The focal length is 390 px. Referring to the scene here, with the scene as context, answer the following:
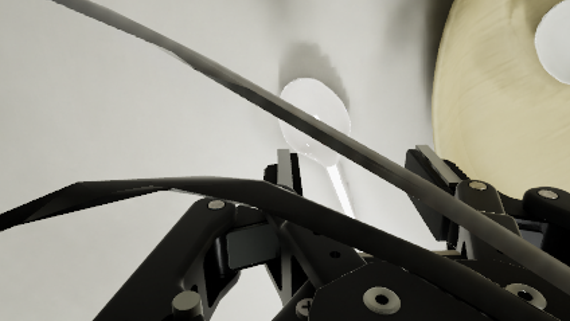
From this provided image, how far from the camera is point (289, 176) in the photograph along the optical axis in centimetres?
13.7

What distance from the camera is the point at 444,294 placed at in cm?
7.1

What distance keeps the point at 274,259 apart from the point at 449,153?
0.123 metres

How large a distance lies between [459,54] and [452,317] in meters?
0.158

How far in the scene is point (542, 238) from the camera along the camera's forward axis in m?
0.115

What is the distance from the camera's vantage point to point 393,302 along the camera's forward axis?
69mm

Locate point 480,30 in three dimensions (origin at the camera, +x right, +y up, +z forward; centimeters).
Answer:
(9.8, 6.5, 19.3)

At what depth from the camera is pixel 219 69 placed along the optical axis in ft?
0.116

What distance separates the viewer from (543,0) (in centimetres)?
18.6

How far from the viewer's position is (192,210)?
11.4 cm

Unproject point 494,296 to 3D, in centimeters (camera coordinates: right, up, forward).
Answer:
(2.1, -1.4, 4.0)

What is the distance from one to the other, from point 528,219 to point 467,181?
0.064 ft

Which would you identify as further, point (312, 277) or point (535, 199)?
point (535, 199)

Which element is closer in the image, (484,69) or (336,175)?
(484,69)

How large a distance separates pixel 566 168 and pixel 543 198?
13.7 centimetres

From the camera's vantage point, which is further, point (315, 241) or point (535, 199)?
point (535, 199)

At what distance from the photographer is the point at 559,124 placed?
21.2 cm
